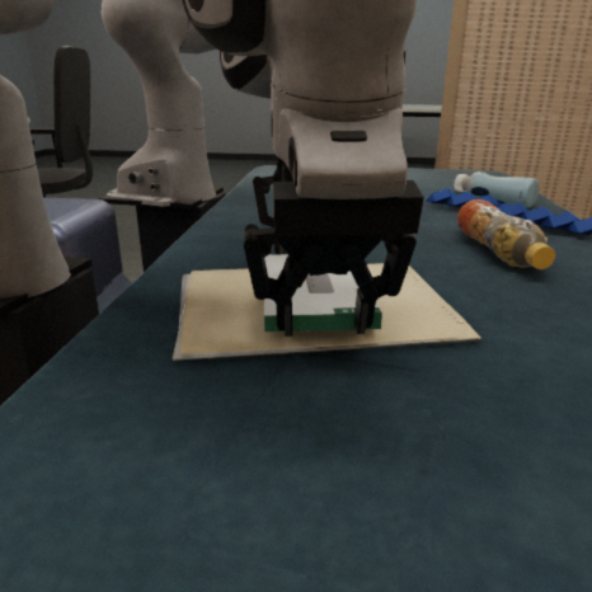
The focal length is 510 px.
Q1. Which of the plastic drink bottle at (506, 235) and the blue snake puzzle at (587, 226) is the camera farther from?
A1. the blue snake puzzle

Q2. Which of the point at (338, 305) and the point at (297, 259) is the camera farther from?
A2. the point at (338, 305)

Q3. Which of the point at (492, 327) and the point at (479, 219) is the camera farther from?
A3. the point at (479, 219)

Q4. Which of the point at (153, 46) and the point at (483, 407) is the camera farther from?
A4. the point at (153, 46)

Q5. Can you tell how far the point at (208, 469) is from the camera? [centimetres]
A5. about 33.3 cm

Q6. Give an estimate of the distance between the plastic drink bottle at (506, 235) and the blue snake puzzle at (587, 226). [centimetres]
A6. about 23.5 cm

